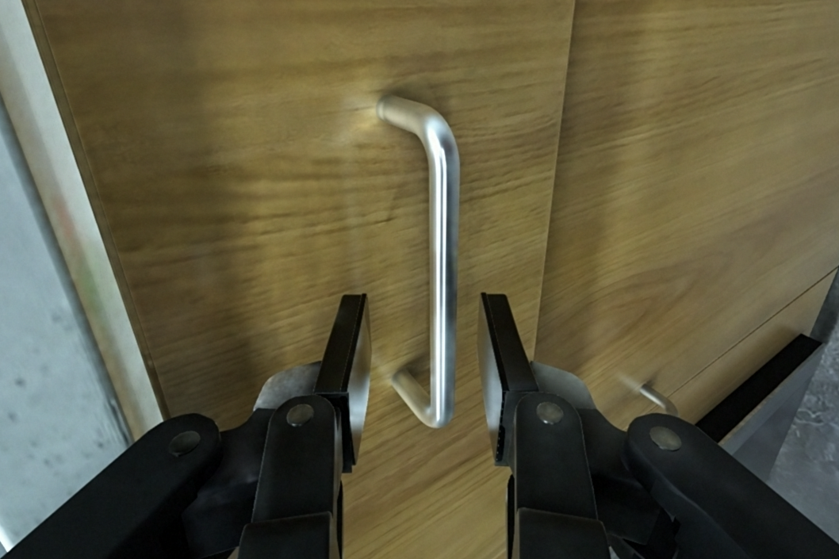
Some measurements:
### Does the spot at (241,77) appear on the left or right relative to the tool tip?
left

### Which way is the spot at (622,189), left or right of the gripper jaws?
right

### What's the camera depth reading for the spot at (241,77)?
~108 mm

